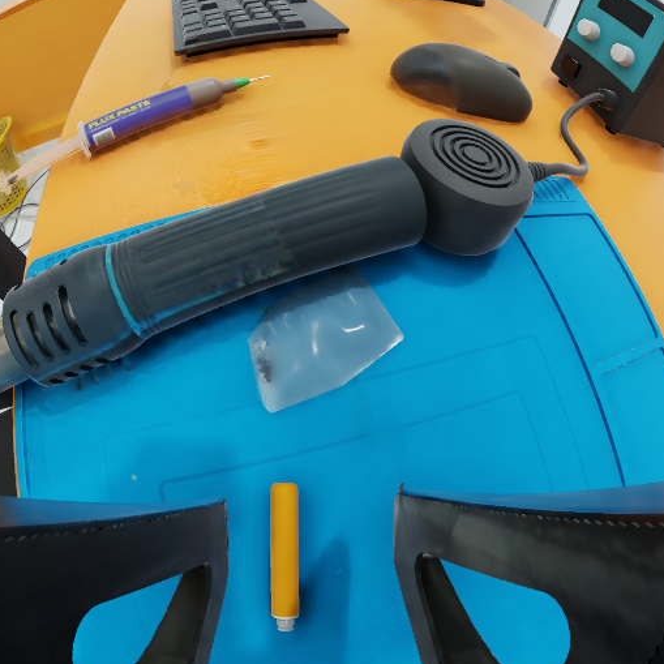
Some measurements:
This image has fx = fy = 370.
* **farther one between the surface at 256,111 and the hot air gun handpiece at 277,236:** the surface at 256,111
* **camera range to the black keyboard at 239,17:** 219 mm
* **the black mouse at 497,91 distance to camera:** 186 mm
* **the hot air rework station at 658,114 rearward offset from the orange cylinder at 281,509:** 102 mm
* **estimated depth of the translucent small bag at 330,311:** 128 mm
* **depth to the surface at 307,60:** 221 mm
